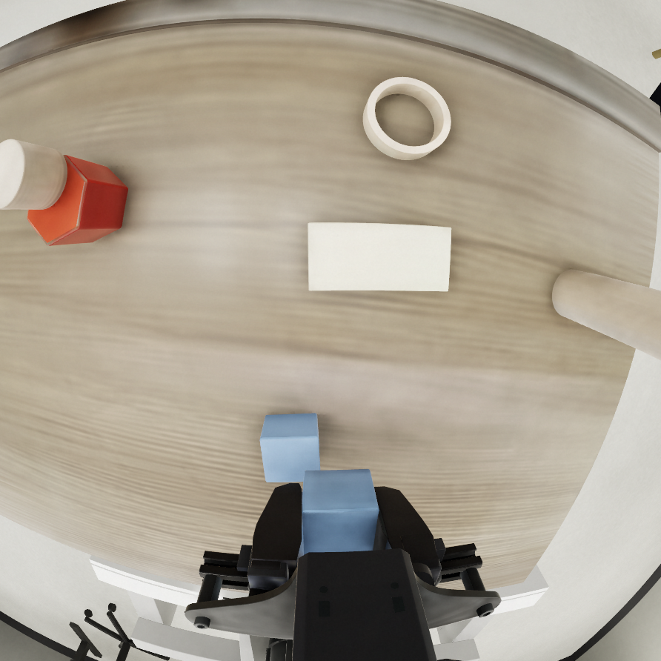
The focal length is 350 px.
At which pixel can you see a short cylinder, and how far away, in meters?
(7, 181), 0.085 meters

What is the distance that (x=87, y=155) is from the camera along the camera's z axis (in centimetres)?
14.6

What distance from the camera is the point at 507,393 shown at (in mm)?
194

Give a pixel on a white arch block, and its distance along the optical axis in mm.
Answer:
(342, 255), 142 mm

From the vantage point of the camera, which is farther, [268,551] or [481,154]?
[481,154]

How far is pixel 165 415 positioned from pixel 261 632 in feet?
0.46

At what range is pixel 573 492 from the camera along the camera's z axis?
0.23 meters

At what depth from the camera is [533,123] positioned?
152 mm

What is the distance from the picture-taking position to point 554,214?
0.547 ft

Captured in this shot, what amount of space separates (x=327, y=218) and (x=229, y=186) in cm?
5.1

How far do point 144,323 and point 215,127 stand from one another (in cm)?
11.0

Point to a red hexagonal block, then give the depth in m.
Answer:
[93, 197], 0.124 m

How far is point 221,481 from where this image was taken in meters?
0.20

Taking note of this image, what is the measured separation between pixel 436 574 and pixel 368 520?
0.04m

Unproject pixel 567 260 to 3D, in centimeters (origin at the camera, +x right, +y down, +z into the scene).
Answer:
(14.1, -4.2, 17.4)

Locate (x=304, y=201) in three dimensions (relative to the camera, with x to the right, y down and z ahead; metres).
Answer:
(-0.012, -0.062, 0.161)

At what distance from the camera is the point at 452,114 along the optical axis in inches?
5.96

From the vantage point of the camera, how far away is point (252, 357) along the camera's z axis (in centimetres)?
18.1

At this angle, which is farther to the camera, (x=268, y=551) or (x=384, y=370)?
(x=384, y=370)

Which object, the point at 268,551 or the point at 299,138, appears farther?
the point at 299,138

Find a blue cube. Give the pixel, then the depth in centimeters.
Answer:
(288, 456), 16.8 centimeters
